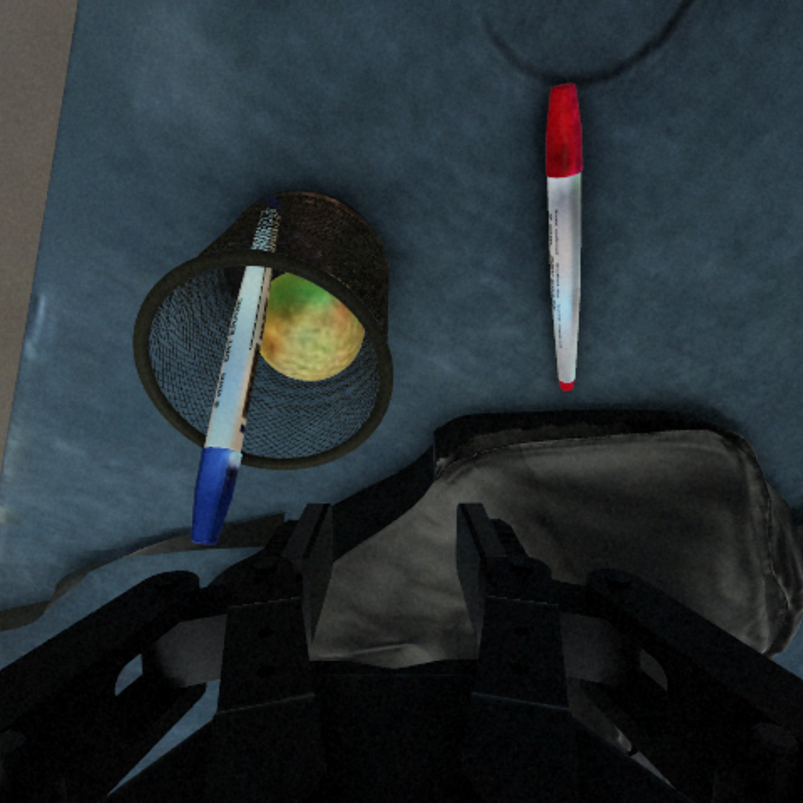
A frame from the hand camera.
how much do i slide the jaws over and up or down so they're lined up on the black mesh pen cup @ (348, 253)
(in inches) 0.7 inches left, then 3.4 inches up.
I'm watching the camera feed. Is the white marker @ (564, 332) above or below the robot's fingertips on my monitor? Above.
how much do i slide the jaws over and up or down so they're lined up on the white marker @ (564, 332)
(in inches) 3.4 inches right, then 2.2 inches up.
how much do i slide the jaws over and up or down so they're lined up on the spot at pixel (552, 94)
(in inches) 2.5 inches right, then 5.9 inches up.
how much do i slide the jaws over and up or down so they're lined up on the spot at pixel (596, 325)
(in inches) 4.2 inches right, then 2.3 inches up.
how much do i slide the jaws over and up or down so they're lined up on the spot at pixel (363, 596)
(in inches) 0.8 inches left, then 4.2 inches down.
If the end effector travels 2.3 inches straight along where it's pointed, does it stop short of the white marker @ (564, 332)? Yes.
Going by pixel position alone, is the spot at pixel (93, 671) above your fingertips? No.
